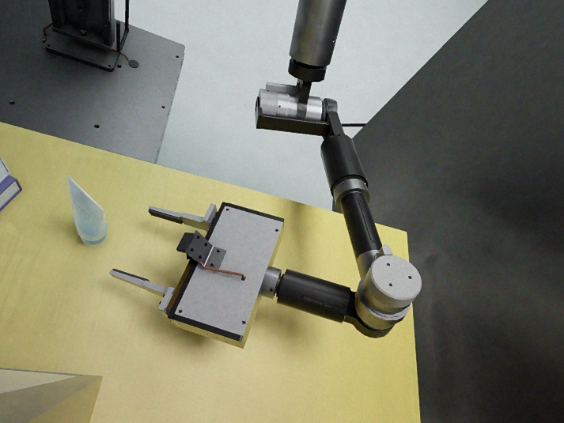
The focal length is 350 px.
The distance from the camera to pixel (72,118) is 90cm.
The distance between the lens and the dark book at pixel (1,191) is 42cm.
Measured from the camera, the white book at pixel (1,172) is 42cm away.
